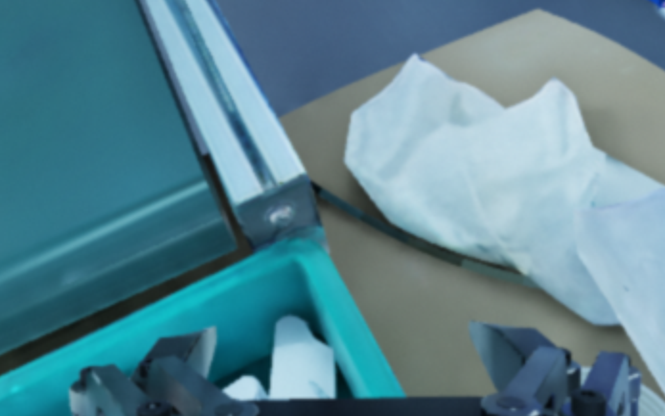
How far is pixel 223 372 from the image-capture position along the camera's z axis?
0.383 meters

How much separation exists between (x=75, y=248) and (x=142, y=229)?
3.5 centimetres

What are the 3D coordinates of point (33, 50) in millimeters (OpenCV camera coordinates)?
(-196, -103, 412)

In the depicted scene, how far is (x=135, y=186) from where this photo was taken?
1.107 feet

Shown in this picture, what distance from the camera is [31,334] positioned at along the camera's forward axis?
0.339 meters

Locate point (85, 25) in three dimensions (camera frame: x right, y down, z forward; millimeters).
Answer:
(-165, -122, 418)

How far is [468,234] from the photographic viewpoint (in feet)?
1.289

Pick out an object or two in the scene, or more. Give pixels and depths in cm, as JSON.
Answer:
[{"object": "white cloth", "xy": [526, 177], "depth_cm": 39.4}]

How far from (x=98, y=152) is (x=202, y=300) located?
0.341 ft

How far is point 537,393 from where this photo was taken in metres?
0.125

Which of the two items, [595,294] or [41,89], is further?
[41,89]

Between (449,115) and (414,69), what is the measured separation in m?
0.049

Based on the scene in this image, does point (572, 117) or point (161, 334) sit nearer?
point (161, 334)

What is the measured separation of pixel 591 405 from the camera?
11.3cm

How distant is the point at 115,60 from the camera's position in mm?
395

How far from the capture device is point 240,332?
36.2cm

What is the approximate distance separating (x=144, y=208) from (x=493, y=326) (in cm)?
20.1

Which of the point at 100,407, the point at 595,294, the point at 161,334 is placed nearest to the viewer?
the point at 100,407
